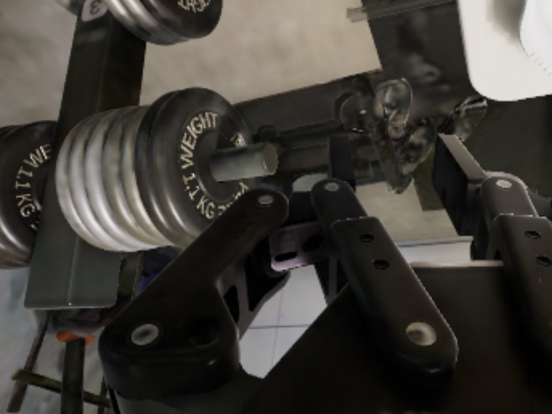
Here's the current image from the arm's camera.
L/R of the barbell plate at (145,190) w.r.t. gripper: left
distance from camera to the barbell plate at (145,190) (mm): 300
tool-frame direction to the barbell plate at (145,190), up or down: down
